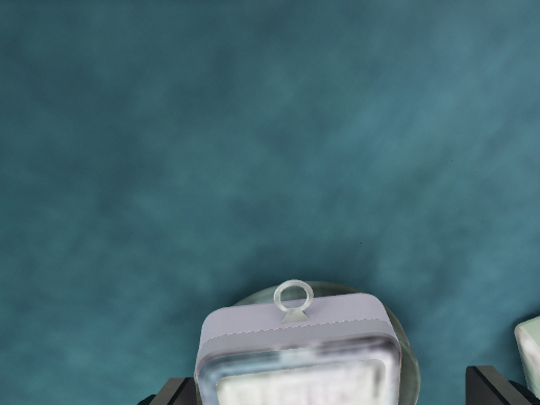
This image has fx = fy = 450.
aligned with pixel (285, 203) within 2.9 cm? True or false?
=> false
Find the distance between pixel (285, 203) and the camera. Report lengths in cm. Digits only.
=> 15.1
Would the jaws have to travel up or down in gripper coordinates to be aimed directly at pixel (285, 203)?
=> up
